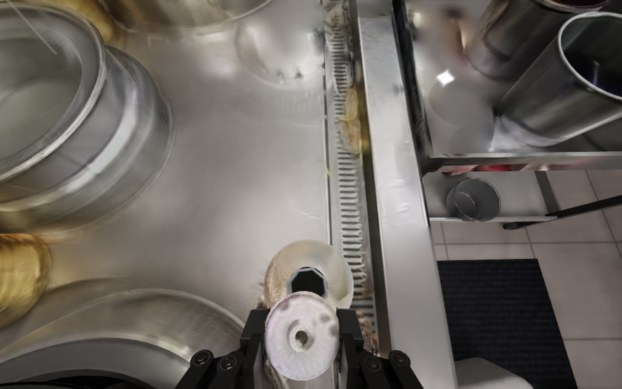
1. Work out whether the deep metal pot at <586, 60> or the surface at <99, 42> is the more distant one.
deep metal pot at <586, 60>
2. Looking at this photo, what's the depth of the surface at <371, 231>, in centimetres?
41.8
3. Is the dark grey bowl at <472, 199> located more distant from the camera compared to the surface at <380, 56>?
yes
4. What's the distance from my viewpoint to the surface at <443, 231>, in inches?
45.0
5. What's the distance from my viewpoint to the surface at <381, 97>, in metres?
0.450
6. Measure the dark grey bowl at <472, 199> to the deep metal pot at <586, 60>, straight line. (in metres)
0.616
